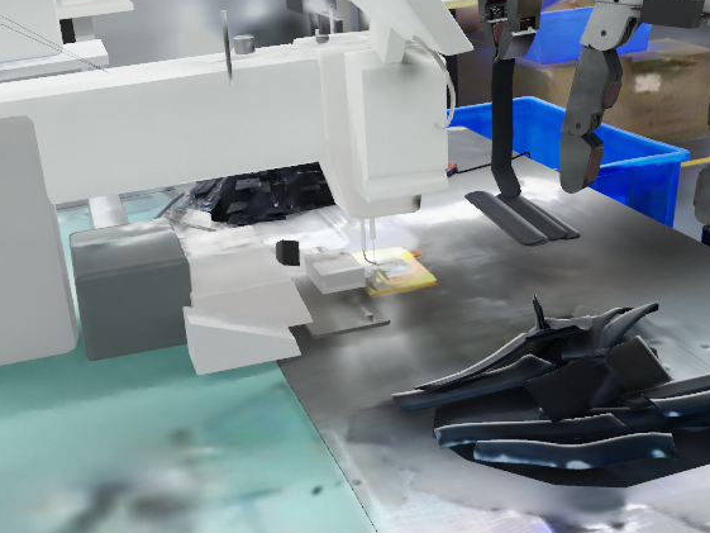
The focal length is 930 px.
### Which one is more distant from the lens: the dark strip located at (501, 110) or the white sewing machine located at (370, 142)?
The dark strip.

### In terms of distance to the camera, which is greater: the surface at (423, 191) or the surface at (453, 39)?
The surface at (423, 191).

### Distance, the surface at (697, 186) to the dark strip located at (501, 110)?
55.2 centimeters.

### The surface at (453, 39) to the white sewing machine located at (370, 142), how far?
16.8 centimeters.

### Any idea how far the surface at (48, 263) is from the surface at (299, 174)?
51.8 centimeters.

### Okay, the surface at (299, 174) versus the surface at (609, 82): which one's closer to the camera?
The surface at (609, 82).

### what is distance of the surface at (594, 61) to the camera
81.9 centimeters.

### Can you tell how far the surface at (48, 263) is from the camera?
93.5 centimeters.

